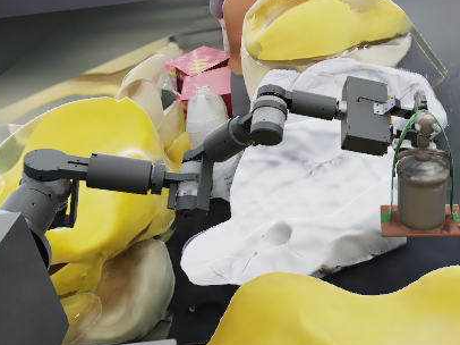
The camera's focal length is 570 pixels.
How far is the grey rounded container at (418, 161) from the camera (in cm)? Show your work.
Actual size ≈ 27.4 cm
Edge pixels: (415, 94), (423, 237)
Size in the image = √((423 − 415)² + (237 − 94)²) = 143 px
Distance = focal length × actual size / size in the image = 570 × 27.4 / 143 = 109.2 cm
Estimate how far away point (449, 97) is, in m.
1.989
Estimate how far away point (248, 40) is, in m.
1.804
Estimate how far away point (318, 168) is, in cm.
154.7
